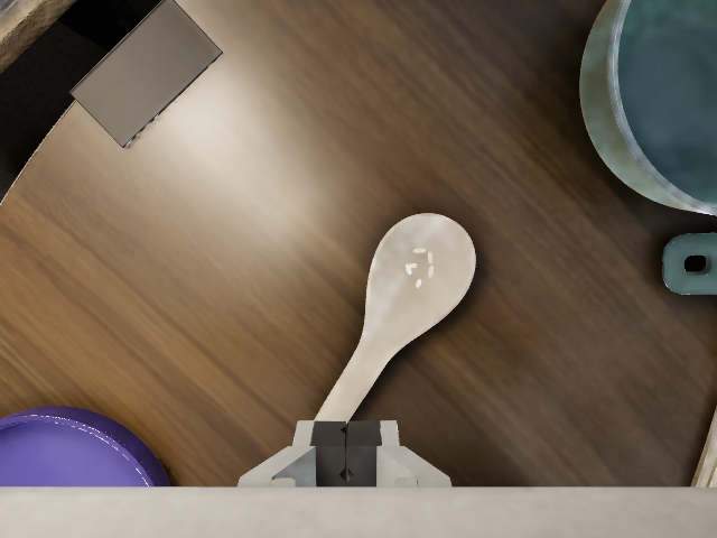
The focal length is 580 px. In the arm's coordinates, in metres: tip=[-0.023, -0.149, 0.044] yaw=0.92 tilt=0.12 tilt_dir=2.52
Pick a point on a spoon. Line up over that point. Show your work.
Spoon: at (421, 271)
Where the gripper would land: (350, 392)
Gap right in the image: about 0.028 m
Gap up in the image: about 0.045 m
Image right, in the arm's axes = (cos(yaw), sin(yaw)) = (cos(0.92), sin(0.92)) = (0.606, 0.796)
Image up, in the arm's axes = (-sin(yaw), cos(yaw)) = (-0.796, 0.606)
Move = gap right * image right + gap up * image up = 0.028 * (0.606, 0.796) + 0.045 * (-0.796, 0.606) = (-0.019, 0.050) m
Goal = tip + move = (-0.023, -0.149) + (-0.019, 0.050) = (-0.042, -0.099) m
Length of the move = sqrt((-0.019)^2 + 0.050^2) = 0.053 m
Already lined up (within 0.02 m)? 0.053 >= 0.02, so no
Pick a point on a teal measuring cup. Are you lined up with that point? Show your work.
Teal measuring cup: at (690, 246)
Where the gripper would land: (350, 392)
Gap right in the image: about 0.127 m
Gap up in the image: about 0.056 m
Image right, in the arm's axes = (cos(yaw), sin(yaw)) = (cos(0.92), sin(0.92)) = (0.606, 0.796)
Image up, in the arm's axes = (-sin(yaw), cos(yaw)) = (-0.796, 0.606)
Move = gap right * image right + gap up * image up = 0.127 * (0.606, 0.796) + 0.056 * (-0.796, 0.606) = (0.032, 0.135) m
Goal = tip + move = (-0.023, -0.149) + (0.032, 0.135) = (0.009, -0.014) m
Length of the move = sqrt(0.032^2 + 0.135^2) = 0.139 m
Lined up (within 0.02 m)? 0.139 >= 0.02, so no
